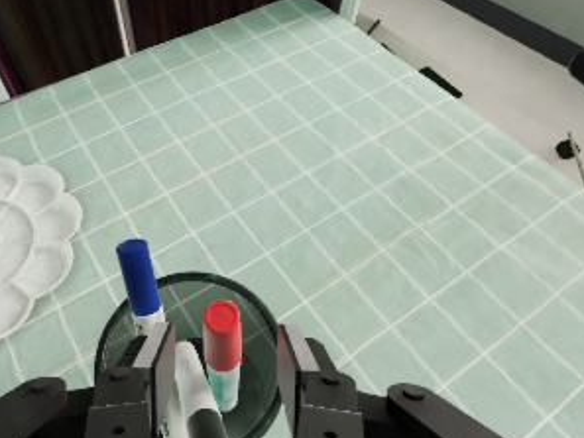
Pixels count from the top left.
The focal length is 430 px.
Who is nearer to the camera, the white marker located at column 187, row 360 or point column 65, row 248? Closer: the white marker located at column 187, row 360
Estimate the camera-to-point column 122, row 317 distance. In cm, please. Maybe 19.6 cm.
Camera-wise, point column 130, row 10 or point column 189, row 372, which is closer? It looks like point column 189, row 372 is nearer.
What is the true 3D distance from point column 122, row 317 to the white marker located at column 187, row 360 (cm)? Close to 5.5 cm.
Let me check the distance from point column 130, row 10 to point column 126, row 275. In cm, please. approx 85.7 cm
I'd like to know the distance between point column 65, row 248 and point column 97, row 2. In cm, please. That's roughly 66.2 cm.
